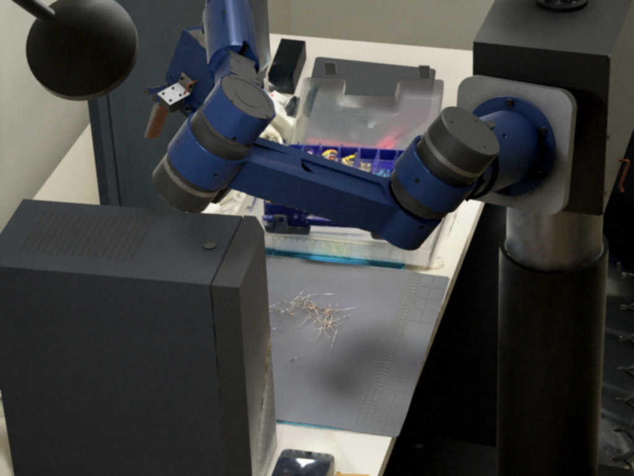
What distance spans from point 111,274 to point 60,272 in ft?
0.224

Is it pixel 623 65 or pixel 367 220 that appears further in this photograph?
pixel 623 65

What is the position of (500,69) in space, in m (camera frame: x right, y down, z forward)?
(0.241, -0.220, 2.507)

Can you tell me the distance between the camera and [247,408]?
8.215 feet

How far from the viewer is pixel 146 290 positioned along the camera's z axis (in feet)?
7.996

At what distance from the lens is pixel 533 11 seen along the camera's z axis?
8.417ft

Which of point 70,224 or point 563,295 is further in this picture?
point 563,295

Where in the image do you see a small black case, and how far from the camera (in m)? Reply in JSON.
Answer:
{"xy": [292, 49], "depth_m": 3.648}

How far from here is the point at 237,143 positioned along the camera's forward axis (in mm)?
2139

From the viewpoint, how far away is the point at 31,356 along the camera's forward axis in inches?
99.87

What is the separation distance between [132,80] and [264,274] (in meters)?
0.523

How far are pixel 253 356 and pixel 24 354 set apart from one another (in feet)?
1.004

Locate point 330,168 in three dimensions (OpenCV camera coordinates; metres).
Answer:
(0.016, -0.082, 2.264)

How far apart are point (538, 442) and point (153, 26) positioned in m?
0.874

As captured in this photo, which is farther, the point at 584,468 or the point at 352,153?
the point at 352,153

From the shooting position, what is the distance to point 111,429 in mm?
2576

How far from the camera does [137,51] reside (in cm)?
162.7

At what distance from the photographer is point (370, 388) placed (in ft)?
9.196
